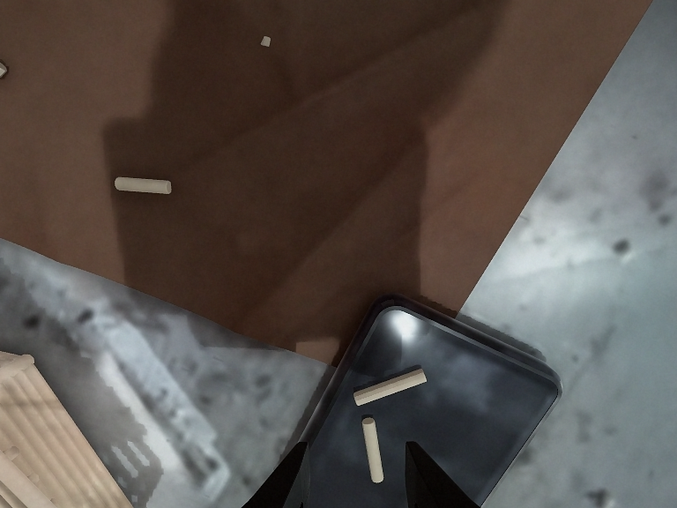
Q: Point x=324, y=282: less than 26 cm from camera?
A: yes
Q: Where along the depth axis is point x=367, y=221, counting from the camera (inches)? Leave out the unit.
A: 5.0
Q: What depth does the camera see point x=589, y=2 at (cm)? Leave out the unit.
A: 11.6
